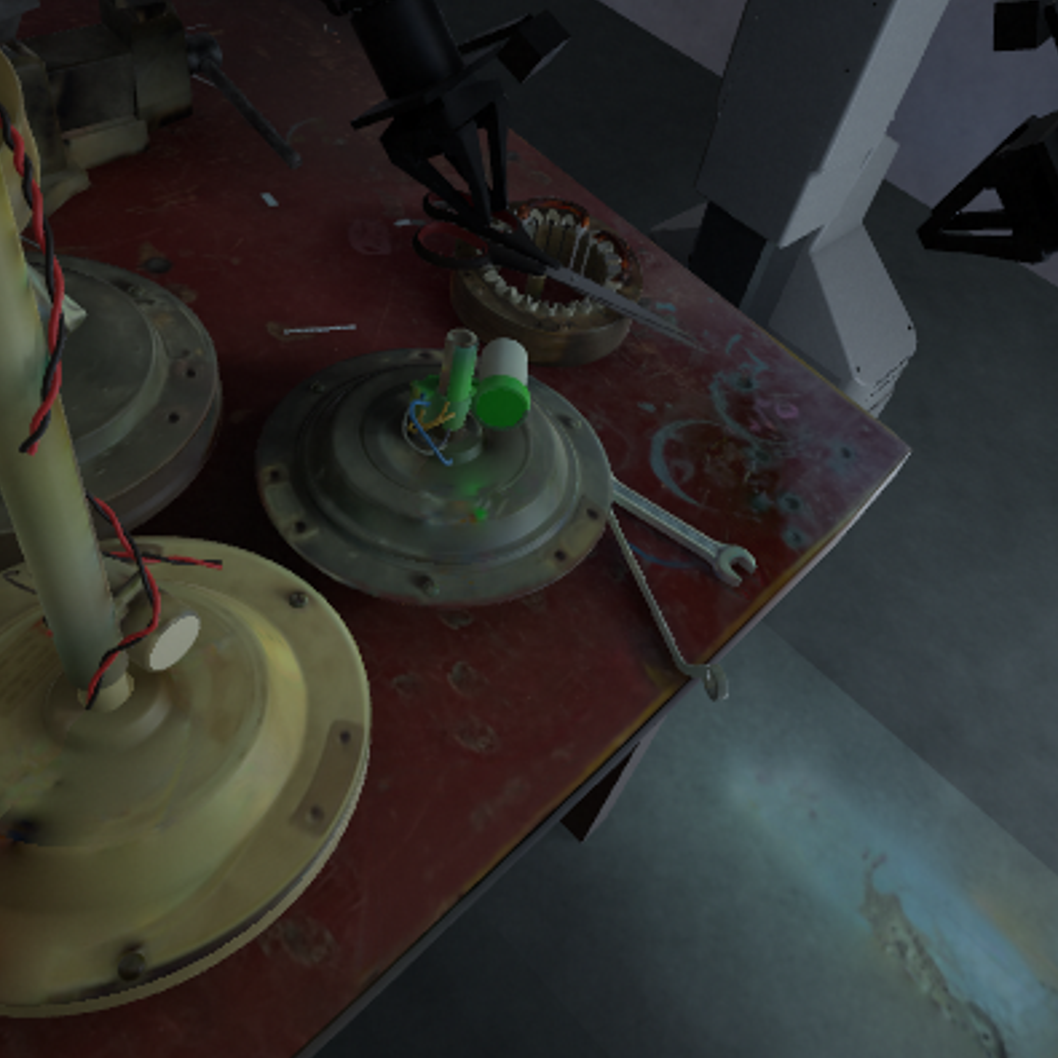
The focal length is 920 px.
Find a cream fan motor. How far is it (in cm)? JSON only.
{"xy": [44, 764], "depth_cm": 35.7}
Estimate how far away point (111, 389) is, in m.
0.479
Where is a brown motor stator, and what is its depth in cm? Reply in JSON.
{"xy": [577, 325], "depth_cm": 66.4}
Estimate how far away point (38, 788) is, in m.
0.351
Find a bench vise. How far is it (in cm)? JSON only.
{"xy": [145, 49], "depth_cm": 70.1}
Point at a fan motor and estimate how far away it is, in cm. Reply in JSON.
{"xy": [467, 448], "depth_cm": 51.7}
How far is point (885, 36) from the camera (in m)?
1.033
